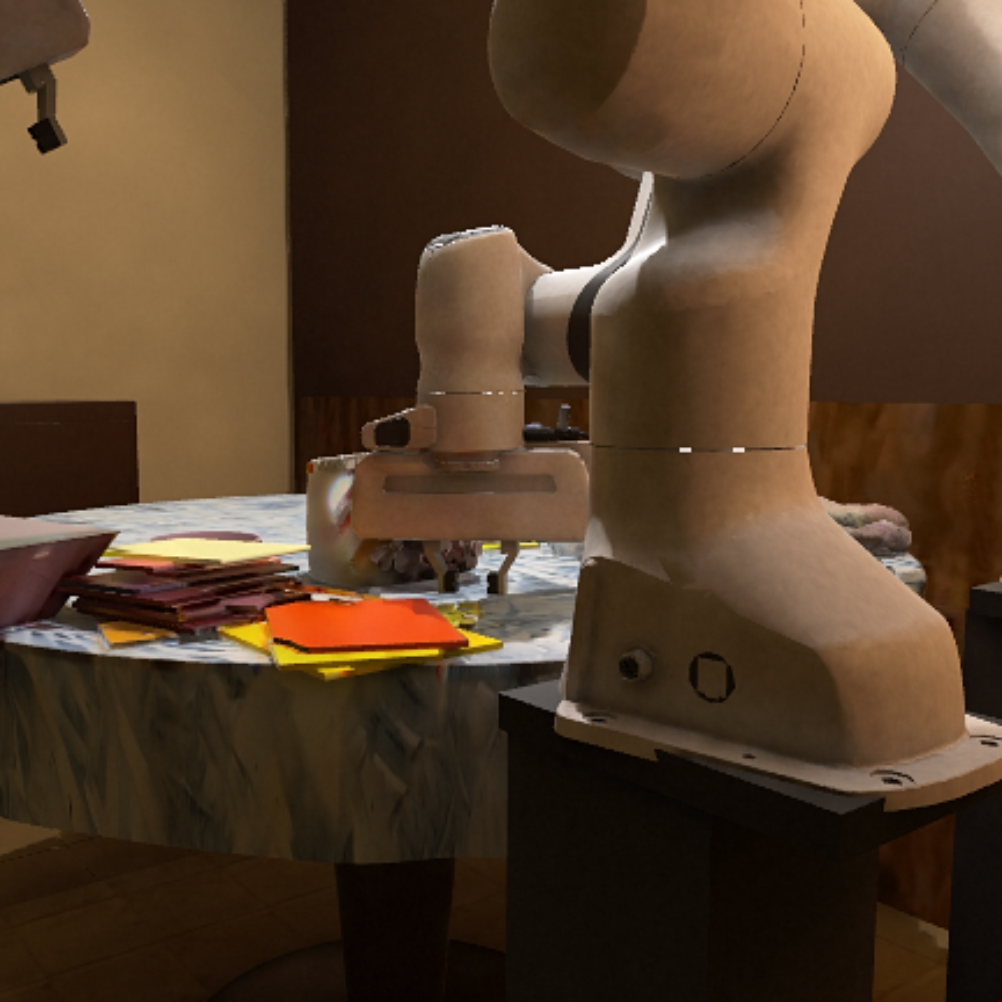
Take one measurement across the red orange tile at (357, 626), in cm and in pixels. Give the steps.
Actual size ~ 12.9 cm
Edges: (269, 629), (449, 623)
Apparent size = sqrt((449 - 269)**2 + (629 - 623)**2) = 180 px
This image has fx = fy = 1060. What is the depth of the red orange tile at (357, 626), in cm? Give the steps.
Distance = focal length * actual size / apparent size = 1060 * 12.9 / 180 = 76.0 cm
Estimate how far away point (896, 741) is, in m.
0.454
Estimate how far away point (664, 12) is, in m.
0.444
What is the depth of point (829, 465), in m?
1.814
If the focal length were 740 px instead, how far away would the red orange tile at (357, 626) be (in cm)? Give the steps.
Distance = focal length * actual size / apparent size = 740 * 12.9 / 180 = 53.0 cm
